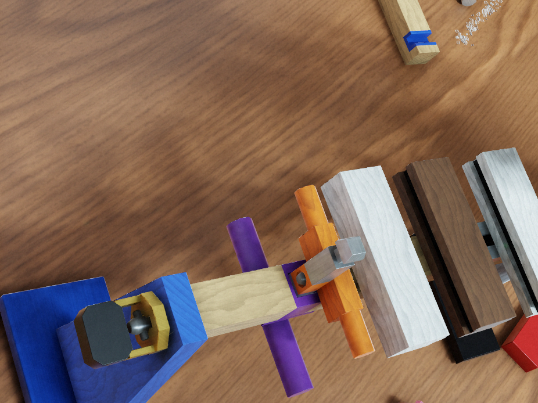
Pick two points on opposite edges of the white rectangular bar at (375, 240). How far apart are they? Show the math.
Real size ≈ 10.1 cm
Endpoints: (348, 170), (419, 348)
Apparent size = √((419 - 348)² + (348 - 170)²) = 192 px
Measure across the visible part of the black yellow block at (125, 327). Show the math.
Real size ≈ 4.2 cm
Endpoints: (78, 340), (167, 317)
Apparent size = √((167 - 78)² + (340 - 317)²) = 92 px
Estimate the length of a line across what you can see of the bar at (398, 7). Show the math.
Real size ≈ 3.0 cm
Endpoints: (384, 14), (417, 0)
Apparent size = √((417 - 384)² + (14 - 0)²) = 36 px
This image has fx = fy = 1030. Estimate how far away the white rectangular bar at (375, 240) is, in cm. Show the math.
Distance = focal length × real size / apparent size = 1030 × 10.1 / 192 = 54.2 cm
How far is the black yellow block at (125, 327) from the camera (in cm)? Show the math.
Distance = focal length × real size / apparent size = 1030 × 4.2 / 92 = 47.0 cm
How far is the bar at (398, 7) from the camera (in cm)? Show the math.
Distance = focal length × real size / apparent size = 1030 × 3.0 / 36 = 85.8 cm
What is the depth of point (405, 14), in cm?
85.9
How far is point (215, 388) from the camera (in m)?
0.64
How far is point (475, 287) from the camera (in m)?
0.57
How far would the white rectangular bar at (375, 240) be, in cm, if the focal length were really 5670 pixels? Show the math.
Distance = focal length × real size / apparent size = 5670 × 10.1 / 192 = 298.3 cm
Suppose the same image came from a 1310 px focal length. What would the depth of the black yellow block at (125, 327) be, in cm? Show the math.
Distance = focal length × real size / apparent size = 1310 × 4.2 / 92 = 59.8 cm
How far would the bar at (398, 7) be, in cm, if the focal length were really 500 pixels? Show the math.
Distance = focal length × real size / apparent size = 500 × 3.0 / 36 = 41.7 cm
